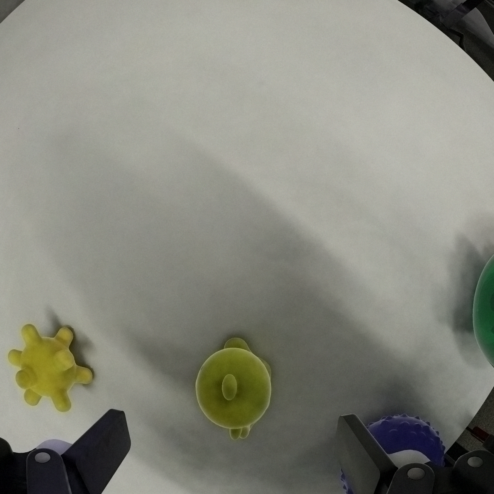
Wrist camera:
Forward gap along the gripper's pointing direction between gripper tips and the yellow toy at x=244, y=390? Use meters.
0.007

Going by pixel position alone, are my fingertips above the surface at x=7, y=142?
No

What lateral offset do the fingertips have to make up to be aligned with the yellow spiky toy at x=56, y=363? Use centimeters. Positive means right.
-12.9

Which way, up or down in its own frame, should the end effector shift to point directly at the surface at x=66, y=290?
up

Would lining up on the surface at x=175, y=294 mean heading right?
No

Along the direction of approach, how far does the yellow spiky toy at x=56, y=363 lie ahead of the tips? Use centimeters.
3.9

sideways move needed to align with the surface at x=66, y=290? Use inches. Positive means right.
-5.9

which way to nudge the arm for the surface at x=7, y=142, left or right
left

